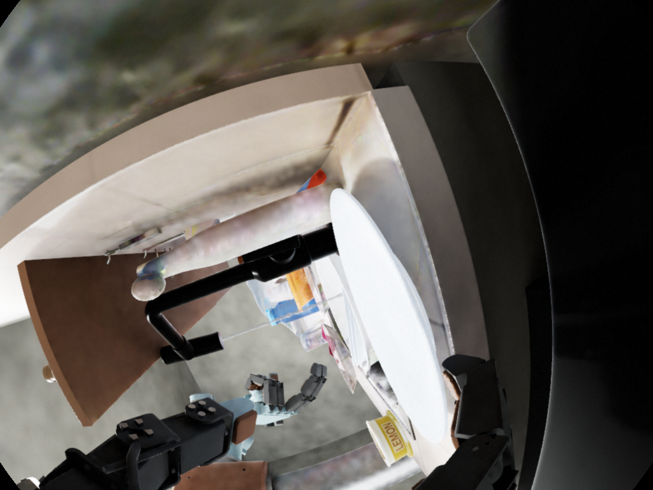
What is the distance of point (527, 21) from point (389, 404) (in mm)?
556

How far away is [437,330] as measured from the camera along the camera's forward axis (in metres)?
0.192

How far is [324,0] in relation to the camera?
0.095m

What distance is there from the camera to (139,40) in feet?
0.246

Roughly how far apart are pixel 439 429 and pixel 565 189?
15.9 cm

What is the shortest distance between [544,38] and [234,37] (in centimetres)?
14.5

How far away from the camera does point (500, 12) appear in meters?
0.073

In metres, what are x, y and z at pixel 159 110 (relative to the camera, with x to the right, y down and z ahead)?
(-0.107, -0.087, 0.136)

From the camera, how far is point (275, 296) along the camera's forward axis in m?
0.993

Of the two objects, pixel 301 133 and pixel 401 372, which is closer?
pixel 301 133

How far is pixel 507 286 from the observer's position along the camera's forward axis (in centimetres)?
19.6

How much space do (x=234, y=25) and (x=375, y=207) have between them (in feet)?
0.592

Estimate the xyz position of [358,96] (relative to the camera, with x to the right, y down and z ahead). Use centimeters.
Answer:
(2.3, -10.7, 17.3)

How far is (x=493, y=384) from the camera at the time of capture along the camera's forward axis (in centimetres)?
7.9

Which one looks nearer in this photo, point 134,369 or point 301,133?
point 301,133

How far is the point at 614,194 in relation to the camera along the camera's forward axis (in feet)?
0.204

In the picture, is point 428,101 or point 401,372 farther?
point 401,372
